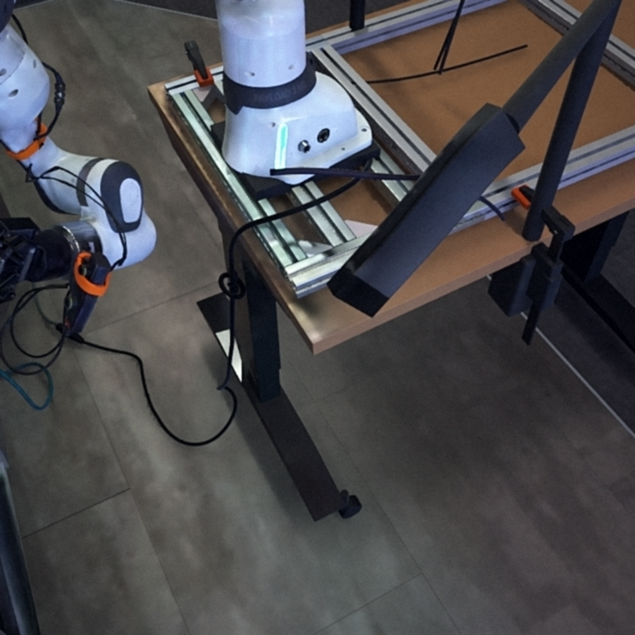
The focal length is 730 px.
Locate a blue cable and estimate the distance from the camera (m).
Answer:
(26, 395), 1.486 m

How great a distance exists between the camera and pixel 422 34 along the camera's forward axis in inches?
53.01

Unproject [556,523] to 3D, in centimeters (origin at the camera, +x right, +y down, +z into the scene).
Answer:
(50.3, 43.5, 154.5)

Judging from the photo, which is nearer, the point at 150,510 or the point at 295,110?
the point at 295,110

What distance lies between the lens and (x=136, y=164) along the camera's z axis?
226.5 cm

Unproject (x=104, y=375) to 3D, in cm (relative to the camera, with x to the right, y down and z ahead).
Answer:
(-51.8, 14.2, 178.0)

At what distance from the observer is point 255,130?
100.2 cm

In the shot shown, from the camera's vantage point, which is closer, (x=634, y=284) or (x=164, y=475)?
(x=164, y=475)

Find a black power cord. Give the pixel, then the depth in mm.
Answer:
(328, 196), 981 mm

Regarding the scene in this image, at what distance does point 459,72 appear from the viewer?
1275 mm

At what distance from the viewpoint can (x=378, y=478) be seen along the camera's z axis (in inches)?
63.40

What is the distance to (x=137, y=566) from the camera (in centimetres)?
149.2

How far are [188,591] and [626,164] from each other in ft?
3.682

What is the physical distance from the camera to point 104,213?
1.138 meters

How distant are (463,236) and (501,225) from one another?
2.37 inches

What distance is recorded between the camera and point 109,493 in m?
1.591

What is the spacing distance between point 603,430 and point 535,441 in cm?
16.6

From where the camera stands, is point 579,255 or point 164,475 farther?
point 579,255

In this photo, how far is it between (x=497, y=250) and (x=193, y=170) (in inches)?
20.62
